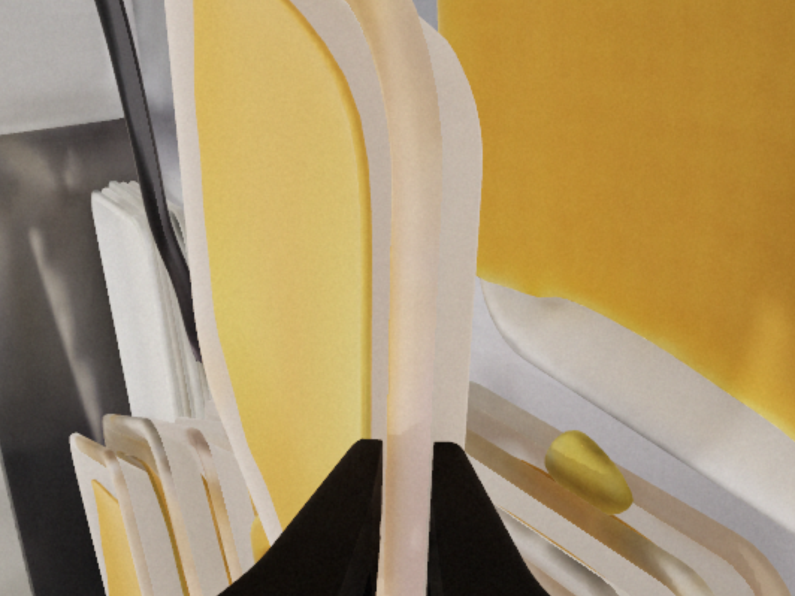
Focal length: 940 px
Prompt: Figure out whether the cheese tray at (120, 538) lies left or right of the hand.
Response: left

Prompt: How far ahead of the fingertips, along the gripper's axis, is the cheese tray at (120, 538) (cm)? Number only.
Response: 20.0

